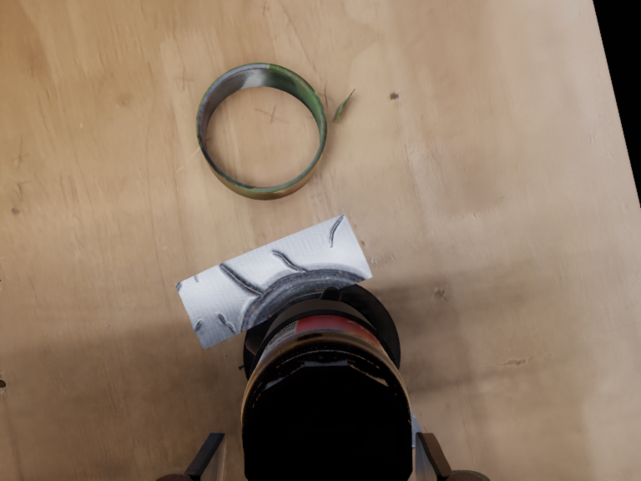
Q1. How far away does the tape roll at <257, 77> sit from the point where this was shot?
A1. 10.4 inches

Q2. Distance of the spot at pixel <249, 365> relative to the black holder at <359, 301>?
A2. 3.4 inches

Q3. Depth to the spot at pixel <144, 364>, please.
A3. 10.8 inches

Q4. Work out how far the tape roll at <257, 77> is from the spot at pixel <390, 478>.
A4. 9.3 inches

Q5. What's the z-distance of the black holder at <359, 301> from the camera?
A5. 10.5 inches

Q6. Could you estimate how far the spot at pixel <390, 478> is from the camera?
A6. 5.8 inches

